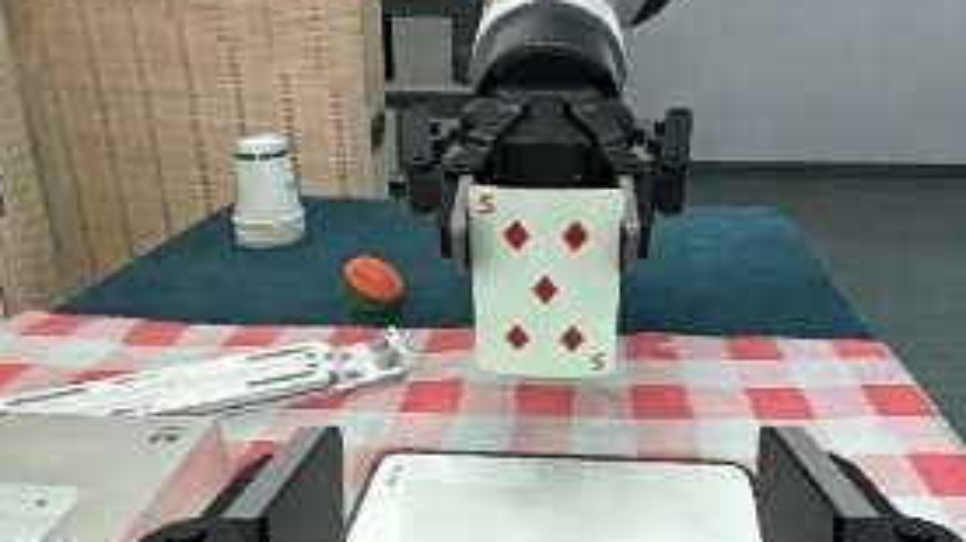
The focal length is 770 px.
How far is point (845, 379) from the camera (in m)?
0.553
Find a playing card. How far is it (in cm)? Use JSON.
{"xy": [537, 260], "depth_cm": 28.7}
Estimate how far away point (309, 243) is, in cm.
84.9
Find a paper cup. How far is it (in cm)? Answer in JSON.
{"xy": [271, 169], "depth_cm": 82.1}
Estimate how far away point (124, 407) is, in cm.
49.9
